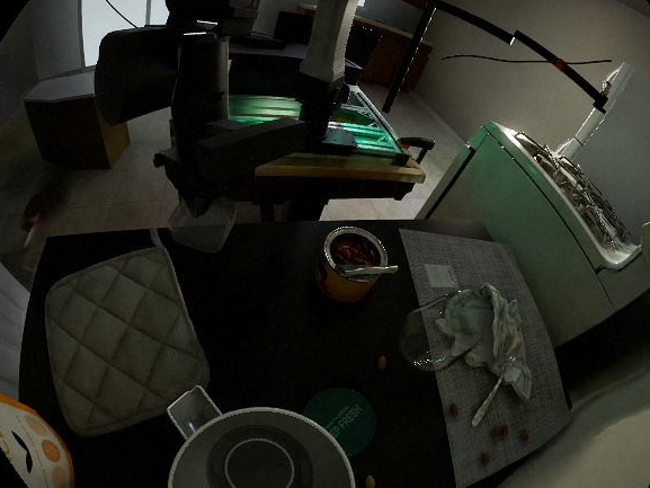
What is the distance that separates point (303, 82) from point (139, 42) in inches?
13.46

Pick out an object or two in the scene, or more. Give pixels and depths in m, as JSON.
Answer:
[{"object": "yellow tin", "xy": [339, 286], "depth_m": 0.336}, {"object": "clear round glass", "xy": [418, 345], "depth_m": 0.279}, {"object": "grey quilted pot holder", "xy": [143, 338], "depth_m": 0.246}]

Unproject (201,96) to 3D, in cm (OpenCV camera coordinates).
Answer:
(-10.7, -12.6, 19.2)

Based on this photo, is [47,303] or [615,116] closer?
[47,303]

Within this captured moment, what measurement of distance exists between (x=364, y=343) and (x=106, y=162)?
1841 millimetres

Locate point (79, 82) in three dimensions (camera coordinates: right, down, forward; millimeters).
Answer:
(-1544, -991, 975)

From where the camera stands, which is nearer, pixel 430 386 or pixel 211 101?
pixel 211 101

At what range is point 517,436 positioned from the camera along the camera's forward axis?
27.4 cm

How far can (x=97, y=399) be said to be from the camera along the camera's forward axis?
7.39 inches

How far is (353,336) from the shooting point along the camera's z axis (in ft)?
1.110

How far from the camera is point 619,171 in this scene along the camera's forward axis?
670 millimetres

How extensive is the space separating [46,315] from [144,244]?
185 millimetres

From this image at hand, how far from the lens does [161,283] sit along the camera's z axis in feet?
0.966

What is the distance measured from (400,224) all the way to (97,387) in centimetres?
53.2

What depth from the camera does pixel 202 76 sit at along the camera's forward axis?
0.589ft

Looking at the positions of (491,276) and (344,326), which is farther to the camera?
(491,276)

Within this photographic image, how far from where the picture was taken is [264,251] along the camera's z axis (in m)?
0.385

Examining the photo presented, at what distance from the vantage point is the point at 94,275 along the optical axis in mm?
266
